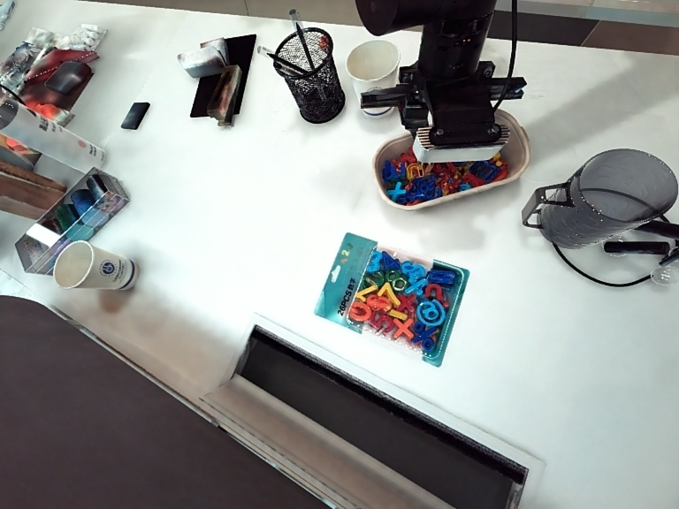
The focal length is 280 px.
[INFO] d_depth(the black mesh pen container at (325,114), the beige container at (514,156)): 4.2 inches
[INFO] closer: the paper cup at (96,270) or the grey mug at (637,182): the grey mug
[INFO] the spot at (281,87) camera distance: 20.3 inches
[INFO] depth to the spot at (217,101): 19.3 inches
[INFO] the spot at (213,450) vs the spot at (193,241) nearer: the spot at (213,450)
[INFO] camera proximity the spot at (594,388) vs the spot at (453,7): the spot at (453,7)
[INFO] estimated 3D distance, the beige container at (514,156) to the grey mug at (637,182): 4.7 inches
